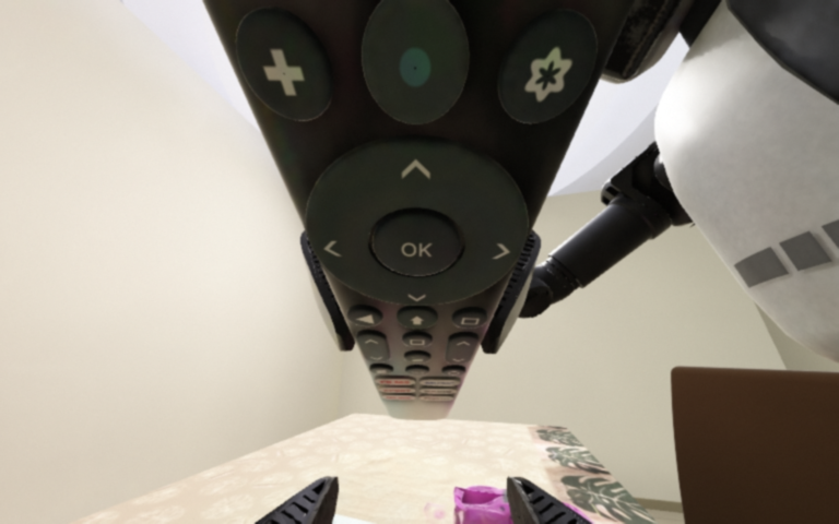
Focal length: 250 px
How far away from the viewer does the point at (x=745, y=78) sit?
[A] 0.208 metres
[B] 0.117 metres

A

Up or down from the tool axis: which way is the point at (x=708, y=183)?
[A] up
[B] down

A

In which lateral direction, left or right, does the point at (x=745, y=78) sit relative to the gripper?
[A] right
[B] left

A

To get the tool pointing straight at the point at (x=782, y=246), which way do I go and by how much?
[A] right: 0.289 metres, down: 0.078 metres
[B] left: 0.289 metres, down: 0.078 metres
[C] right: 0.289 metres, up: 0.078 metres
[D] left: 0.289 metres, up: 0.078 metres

C

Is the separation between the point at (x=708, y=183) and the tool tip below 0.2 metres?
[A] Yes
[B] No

B

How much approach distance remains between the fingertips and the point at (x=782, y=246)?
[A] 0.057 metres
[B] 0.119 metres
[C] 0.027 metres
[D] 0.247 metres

B

